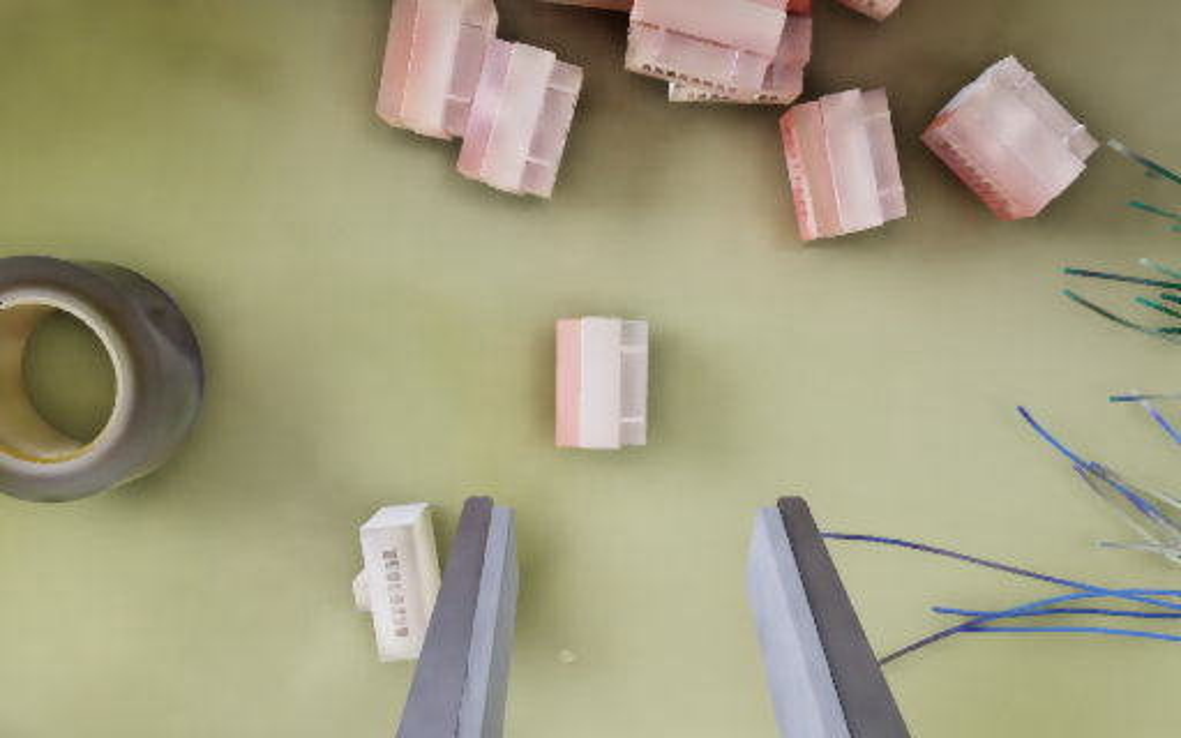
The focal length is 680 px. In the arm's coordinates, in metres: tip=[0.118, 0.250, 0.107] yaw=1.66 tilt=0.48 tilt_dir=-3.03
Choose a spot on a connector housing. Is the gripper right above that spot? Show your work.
Connector housing: at (515, 107)
Spot straight below the gripper: (619, 450)
Gap right in the picture ≈ -0.024 m
Gap up in the picture ≈ 0.082 m
Picture right, in the arm's axes = (cos(yaw), sin(yaw)) = (cos(1.66), sin(1.66)) = (-0.089, 0.996)
Picture up, in the arm's axes = (-sin(yaw), cos(yaw)) = (-0.996, -0.089)
Move = gap right · picture right + gap up · picture up = -0.024 · (-0.089, 0.996) + 0.082 · (-0.996, -0.089) = (-0.080, -0.031) m
Goal = tip + move = (0.118, 0.250) + (-0.080, -0.031) = (0.038, 0.219) m
Distance to move = √((-0.080)² + (-0.031)²) = 0.086 m
Lined up (within 0.02 m)? 0.086 ≥ 0.02, so no
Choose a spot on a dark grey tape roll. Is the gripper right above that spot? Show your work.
Dark grey tape roll: at (31, 455)
Spot straight below the gripper: (619, 450)
Gap right in the picture ≈ -0.140 m
Gap up in the picture ≈ 0.002 m
Picture right, in the arm's axes = (cos(yaw), sin(yaw)) = (cos(1.66), sin(1.66)) = (-0.089, 0.996)
Picture up, in the arm's axes = (-sin(yaw), cos(yaw)) = (-0.996, -0.089)
Move = gap right · picture right + gap up · picture up = -0.140 · (-0.089, 0.996) + 0.002 · (-0.996, -0.089) = (0.010, -0.140) m
Goal = tip + move = (0.118, 0.250) + (0.010, -0.140) = (0.128, 0.110) m
Distance to move = √(0.010² + (-0.140)²) = 0.140 m
Lined up (within 0.02 m)? 0.140 ≥ 0.02, so no
